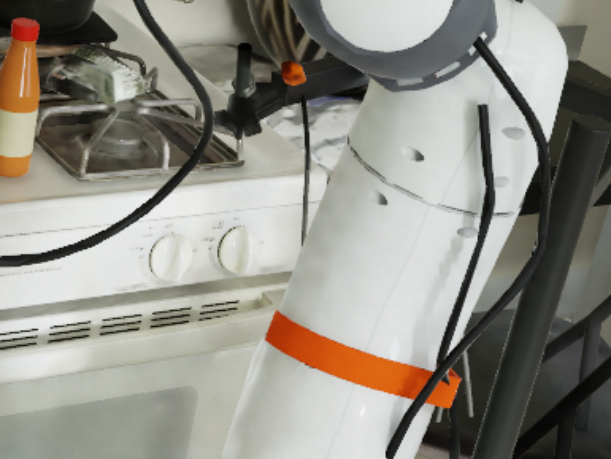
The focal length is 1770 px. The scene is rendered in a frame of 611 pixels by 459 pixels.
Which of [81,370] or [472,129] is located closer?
[472,129]

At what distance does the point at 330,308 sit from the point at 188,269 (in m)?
0.884

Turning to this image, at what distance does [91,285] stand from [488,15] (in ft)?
3.205

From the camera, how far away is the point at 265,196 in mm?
1953

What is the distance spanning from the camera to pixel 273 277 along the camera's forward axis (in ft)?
6.627

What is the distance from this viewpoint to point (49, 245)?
71.12 inches

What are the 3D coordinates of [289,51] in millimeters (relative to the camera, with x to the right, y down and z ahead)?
(-24, -265, 2656)

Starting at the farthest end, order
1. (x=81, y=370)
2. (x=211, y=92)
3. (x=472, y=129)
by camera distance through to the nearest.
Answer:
(x=211, y=92)
(x=81, y=370)
(x=472, y=129)

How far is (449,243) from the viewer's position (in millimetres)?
1020

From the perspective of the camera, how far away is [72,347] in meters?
1.804

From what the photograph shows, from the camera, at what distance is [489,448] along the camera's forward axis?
4.948ft

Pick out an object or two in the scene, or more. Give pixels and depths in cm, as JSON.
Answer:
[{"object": "black folding chair", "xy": [586, 413], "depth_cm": 262.6}, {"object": "scrubbing brush", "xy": [91, 78], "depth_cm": 196.8}, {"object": "sauce bottle", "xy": [2, 158], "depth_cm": 183.2}]

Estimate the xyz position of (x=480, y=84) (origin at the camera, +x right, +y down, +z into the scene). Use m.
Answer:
(0.095, -0.079, 0.984)

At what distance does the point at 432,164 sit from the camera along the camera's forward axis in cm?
100.0

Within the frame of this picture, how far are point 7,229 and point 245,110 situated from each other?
0.344 meters

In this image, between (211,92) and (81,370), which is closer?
(81,370)

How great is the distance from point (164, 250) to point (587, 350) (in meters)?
0.916

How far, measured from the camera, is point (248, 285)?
198.9cm
